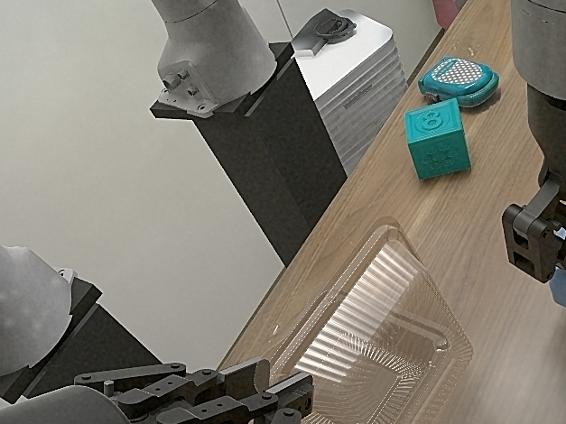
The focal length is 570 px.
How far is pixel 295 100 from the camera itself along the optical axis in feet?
3.150

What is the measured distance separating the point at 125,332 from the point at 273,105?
1.378ft

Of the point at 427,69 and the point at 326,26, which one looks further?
the point at 326,26

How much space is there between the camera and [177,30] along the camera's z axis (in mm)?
839

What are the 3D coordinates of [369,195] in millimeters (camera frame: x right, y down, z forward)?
(97, -18, 652)

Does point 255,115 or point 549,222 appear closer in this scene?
point 549,222

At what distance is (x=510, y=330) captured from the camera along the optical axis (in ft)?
1.555

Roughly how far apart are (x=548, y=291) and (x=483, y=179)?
0.505 feet

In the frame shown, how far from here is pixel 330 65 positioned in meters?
1.432

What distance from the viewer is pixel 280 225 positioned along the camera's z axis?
3.602 feet

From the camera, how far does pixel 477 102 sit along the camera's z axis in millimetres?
668

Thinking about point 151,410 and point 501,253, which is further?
point 501,253

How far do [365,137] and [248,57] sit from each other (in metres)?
0.669

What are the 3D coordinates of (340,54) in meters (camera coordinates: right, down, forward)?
(0.140, -0.385, 1.449)

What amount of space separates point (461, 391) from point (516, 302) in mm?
94

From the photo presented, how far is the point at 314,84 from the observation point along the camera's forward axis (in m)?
1.402

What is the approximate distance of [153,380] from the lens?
0.965 feet
